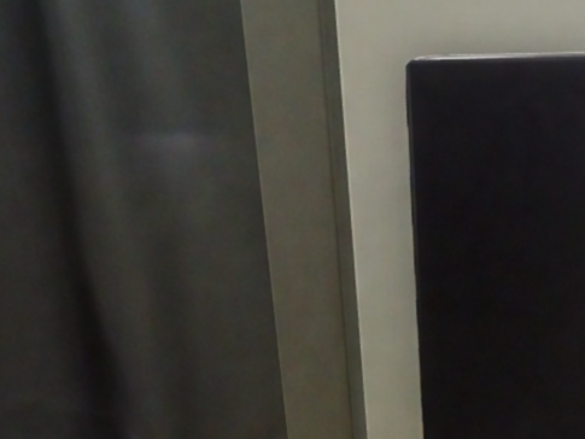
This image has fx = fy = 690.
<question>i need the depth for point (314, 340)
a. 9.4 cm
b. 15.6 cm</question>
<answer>b</answer>
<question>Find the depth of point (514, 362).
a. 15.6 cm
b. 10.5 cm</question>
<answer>b</answer>
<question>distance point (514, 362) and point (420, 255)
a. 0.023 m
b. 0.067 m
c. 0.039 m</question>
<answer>a</answer>
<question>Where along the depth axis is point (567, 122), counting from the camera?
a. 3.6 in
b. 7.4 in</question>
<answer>a</answer>
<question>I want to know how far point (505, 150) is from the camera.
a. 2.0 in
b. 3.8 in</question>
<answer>b</answer>
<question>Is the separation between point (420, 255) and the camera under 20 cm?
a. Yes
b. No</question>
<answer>a</answer>
